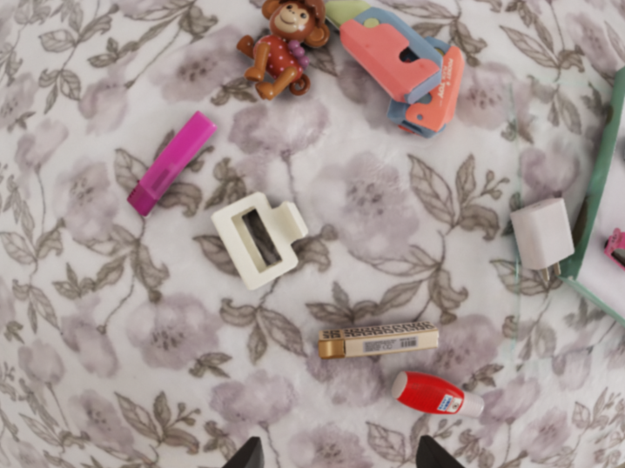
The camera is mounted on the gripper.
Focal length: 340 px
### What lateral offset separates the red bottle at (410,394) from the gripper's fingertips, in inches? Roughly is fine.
right 2 inches

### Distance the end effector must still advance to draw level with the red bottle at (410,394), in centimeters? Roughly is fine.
approximately 10 centimeters

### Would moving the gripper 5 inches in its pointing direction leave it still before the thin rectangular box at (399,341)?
no

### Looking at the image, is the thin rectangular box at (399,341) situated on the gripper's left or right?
right

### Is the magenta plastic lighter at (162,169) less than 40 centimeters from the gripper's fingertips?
yes

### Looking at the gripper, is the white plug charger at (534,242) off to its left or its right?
right

